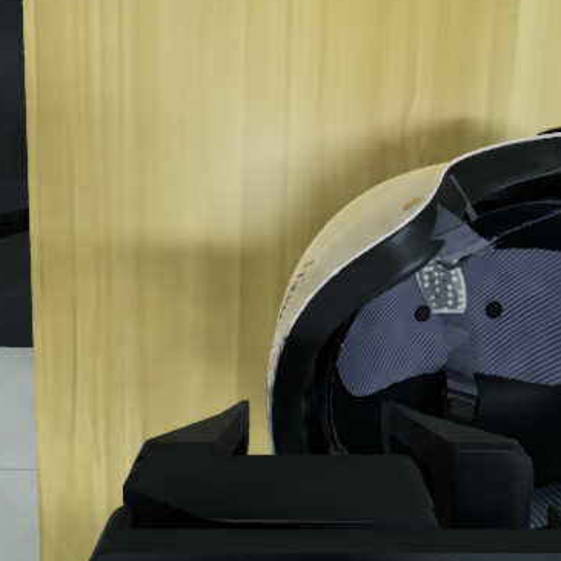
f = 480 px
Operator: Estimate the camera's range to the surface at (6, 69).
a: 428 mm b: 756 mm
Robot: b
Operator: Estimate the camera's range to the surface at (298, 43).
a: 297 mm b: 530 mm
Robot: a
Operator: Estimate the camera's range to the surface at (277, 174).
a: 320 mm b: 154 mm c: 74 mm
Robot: a
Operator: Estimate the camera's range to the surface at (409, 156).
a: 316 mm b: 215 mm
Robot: a
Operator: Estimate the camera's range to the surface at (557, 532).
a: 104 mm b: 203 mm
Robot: a
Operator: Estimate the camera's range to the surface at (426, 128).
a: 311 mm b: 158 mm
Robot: a
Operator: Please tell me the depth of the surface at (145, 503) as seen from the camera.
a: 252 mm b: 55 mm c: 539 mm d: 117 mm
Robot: d
